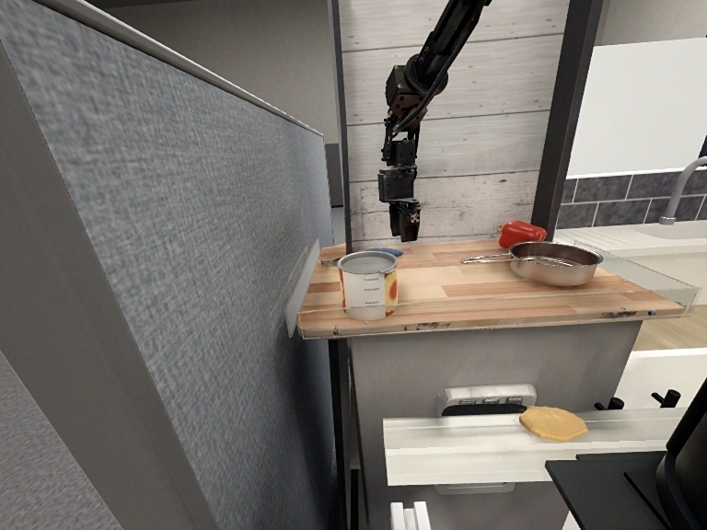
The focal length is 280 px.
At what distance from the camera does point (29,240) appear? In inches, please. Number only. 3.8
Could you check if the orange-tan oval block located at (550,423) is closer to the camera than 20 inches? yes
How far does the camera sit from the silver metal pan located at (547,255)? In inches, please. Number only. 15.8
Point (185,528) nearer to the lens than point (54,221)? no
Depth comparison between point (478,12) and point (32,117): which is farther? point (478,12)
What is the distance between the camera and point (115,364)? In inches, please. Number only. 4.7
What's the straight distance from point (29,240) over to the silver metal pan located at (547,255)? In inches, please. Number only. 19.7
